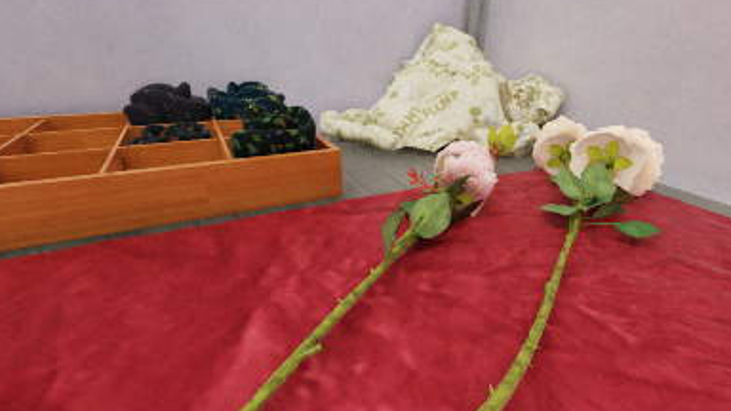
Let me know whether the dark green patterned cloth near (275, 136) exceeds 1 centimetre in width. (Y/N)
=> Y
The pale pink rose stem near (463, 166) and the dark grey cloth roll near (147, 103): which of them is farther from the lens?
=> As for the pale pink rose stem near (463, 166) and the dark grey cloth roll near (147, 103), the farther away is the dark grey cloth roll.
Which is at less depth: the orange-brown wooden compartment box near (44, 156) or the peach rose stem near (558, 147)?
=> The orange-brown wooden compartment box near (44, 156) and the peach rose stem near (558, 147) differ in depth, and the closer of them is the orange-brown wooden compartment box.
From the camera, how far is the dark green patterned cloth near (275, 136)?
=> The dark green patterned cloth near (275, 136) sits 30.2 centimetres from the camera.
